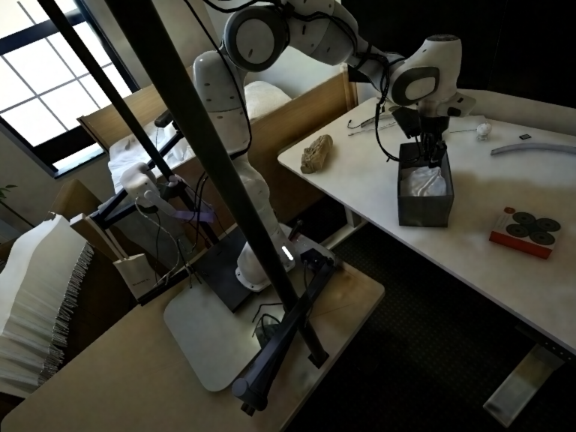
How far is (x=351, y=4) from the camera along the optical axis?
3.638 feet

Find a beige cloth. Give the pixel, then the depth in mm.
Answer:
(308, 160), 1186 mm

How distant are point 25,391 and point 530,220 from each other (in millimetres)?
1832

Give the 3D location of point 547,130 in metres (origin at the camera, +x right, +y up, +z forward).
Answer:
(0.975, 0.322, 1.001)

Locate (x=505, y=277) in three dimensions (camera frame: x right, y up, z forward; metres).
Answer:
(0.552, -0.157, 0.677)

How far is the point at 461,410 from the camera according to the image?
1117mm

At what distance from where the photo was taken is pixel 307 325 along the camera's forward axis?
0.559 meters

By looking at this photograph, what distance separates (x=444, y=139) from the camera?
1.127 metres

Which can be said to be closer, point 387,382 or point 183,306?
point 183,306

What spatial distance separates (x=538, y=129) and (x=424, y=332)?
3.335 ft

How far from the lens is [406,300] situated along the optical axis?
4.904 feet

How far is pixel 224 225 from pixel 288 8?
1212mm

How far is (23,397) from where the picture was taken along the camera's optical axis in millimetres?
1024

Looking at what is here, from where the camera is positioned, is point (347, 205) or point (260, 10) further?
point (347, 205)

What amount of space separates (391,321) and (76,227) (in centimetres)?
156.7

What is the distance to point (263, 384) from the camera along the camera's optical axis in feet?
1.447

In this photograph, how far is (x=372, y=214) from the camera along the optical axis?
950 mm

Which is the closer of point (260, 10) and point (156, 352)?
point (260, 10)
